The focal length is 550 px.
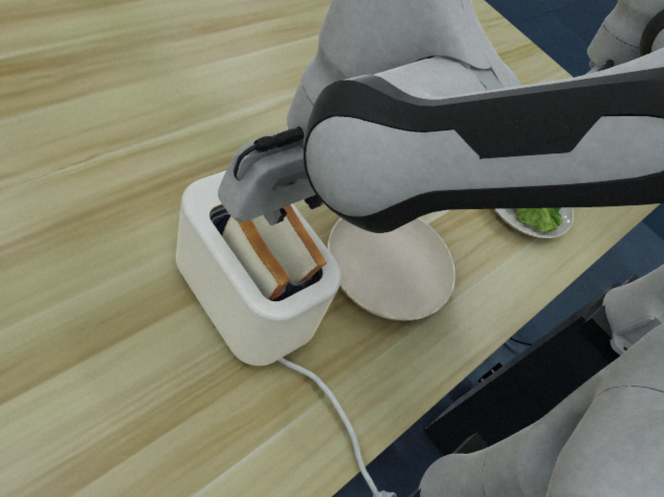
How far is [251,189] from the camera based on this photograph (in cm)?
47.0

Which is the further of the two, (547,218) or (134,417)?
(547,218)

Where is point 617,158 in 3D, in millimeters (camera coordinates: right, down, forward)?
(130, -41, 249)

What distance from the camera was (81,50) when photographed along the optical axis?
998mm

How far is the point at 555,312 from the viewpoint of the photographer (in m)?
1.906

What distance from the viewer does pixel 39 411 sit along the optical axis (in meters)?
0.658

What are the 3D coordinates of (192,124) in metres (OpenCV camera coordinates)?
(-0.243, -0.217, 0.973)

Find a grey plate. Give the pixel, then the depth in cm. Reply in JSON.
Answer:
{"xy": [506, 214], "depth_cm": 105.0}

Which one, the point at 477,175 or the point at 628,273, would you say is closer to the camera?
the point at 477,175

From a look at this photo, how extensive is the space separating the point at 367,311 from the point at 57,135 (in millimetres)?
562

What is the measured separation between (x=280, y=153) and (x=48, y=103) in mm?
626

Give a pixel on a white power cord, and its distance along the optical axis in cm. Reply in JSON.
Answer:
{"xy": [317, 382], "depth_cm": 71.5}

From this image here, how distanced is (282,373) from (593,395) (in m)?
0.408

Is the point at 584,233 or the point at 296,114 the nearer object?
the point at 296,114

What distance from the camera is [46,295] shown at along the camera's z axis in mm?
737

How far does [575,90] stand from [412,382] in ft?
2.035

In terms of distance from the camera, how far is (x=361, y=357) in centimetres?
81.0

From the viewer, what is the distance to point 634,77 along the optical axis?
0.238 m

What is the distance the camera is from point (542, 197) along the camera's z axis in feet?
0.910
